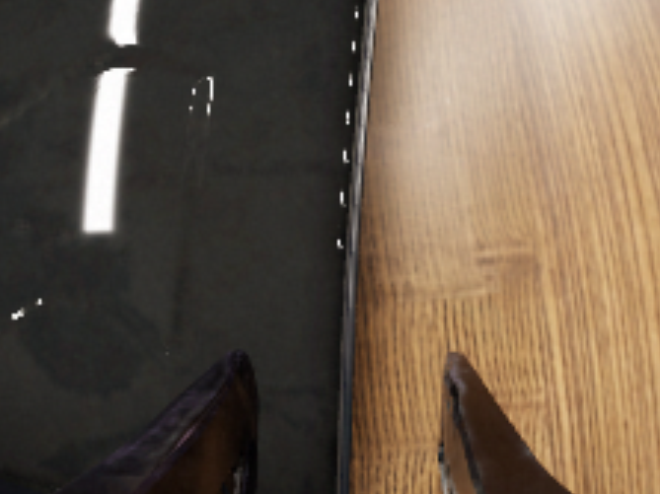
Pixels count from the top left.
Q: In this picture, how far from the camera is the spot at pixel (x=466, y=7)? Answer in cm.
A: ~14.4cm
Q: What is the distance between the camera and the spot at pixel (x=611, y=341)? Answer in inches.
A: ~5.0in
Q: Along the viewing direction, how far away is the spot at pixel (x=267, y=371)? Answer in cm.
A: ~13.1cm
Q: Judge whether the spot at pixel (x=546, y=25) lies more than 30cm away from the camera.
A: no
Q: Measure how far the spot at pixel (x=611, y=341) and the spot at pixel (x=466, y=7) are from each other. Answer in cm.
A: ~9.5cm
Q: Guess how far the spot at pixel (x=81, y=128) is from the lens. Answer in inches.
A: ~5.8in
